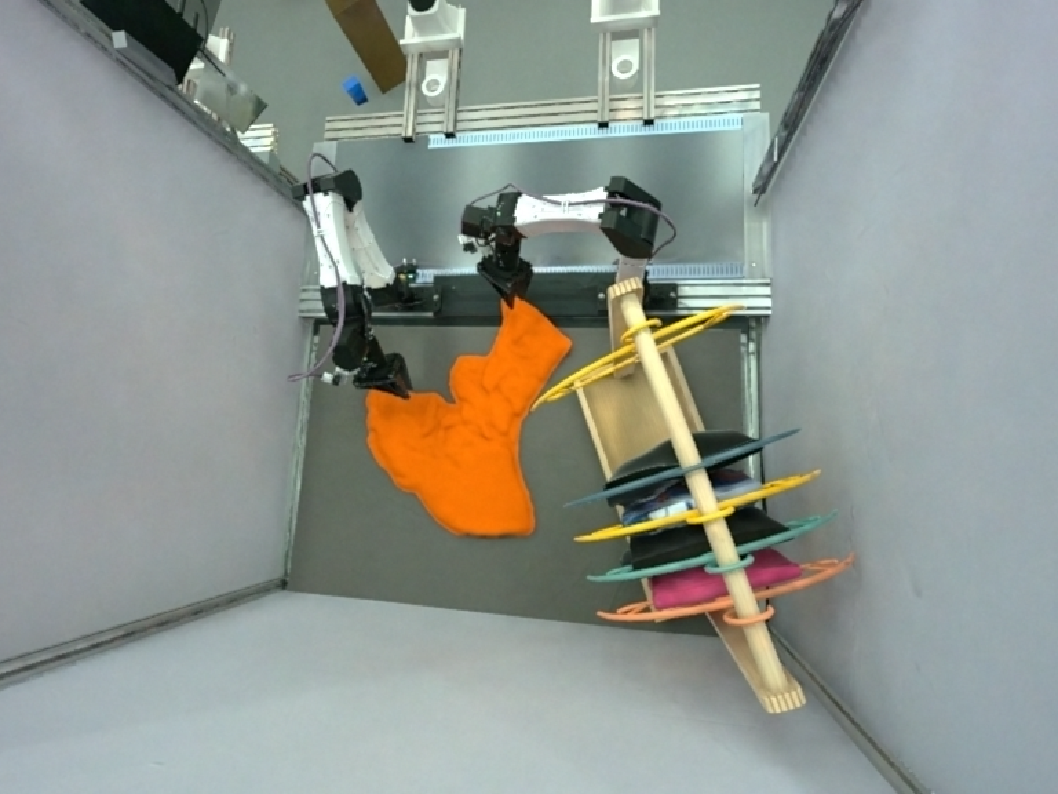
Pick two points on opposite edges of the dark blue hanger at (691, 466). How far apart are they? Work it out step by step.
Real size ≈ 36.2 cm
Opposite edges: (570, 507), (800, 431)
Size in the image = sqrt((800 - 570)^2 + (507 - 431)^2) = 242 px
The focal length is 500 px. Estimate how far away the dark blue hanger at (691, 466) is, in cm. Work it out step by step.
Distance = focal length * real size / size in the image = 500 * 36.2 / 242 = 74.8 cm
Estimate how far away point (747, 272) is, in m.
1.22
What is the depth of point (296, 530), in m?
1.32
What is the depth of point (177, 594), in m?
1.04
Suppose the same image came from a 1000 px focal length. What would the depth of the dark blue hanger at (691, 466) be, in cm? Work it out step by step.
Distance = focal length * real size / size in the image = 1000 * 36.2 / 242 = 149.6 cm
